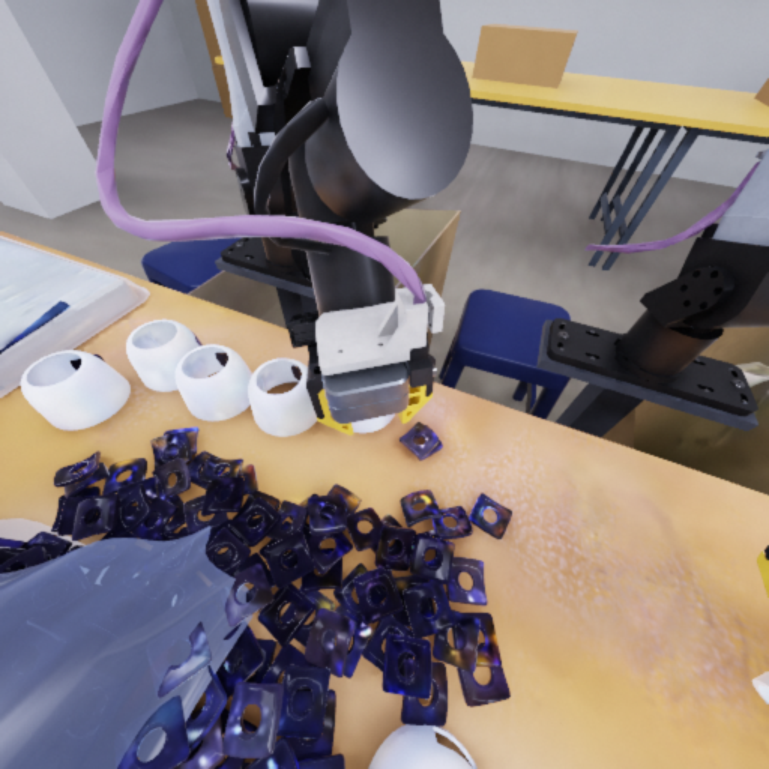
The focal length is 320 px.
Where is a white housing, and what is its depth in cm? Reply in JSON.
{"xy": [80, 401], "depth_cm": 27.4}
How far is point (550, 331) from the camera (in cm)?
38.5
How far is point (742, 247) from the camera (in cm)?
23.3
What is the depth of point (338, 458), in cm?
28.2
